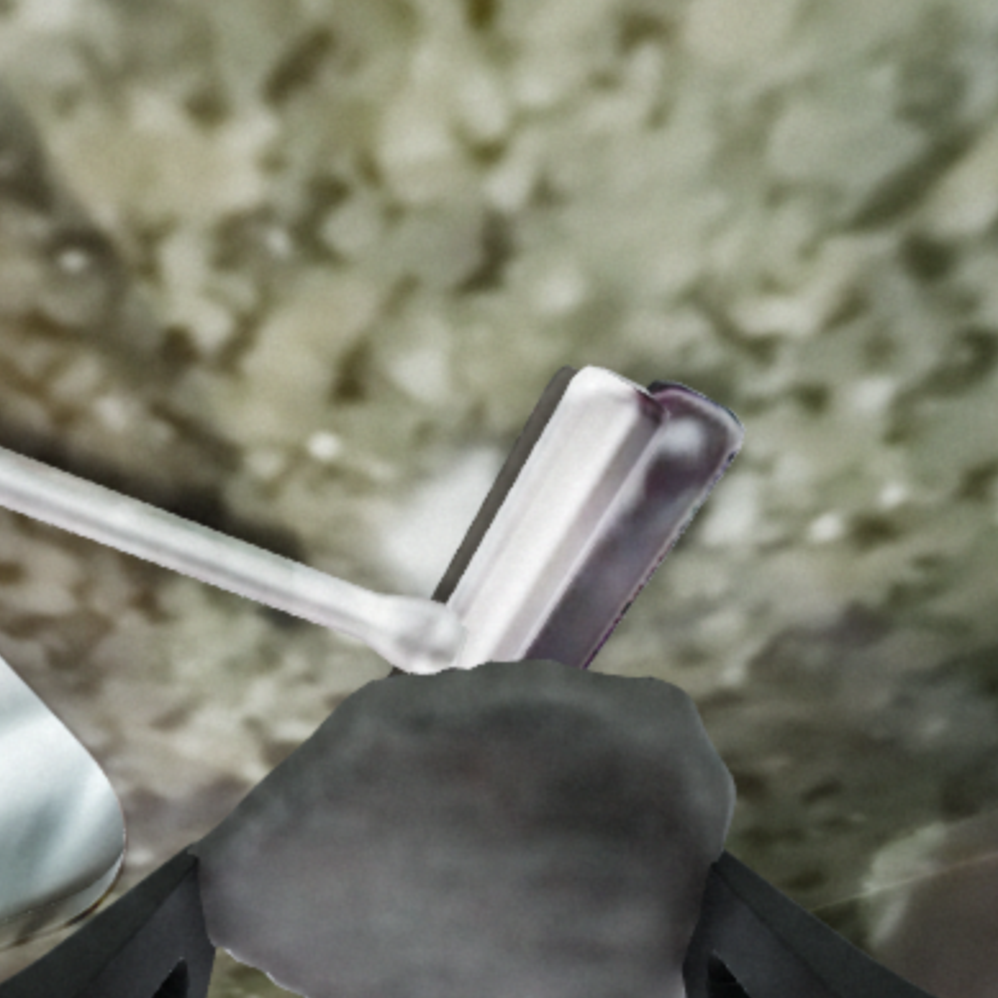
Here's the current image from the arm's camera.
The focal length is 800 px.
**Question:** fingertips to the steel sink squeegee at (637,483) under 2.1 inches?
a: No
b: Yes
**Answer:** a

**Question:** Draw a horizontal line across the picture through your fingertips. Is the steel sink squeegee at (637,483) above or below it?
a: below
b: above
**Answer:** b

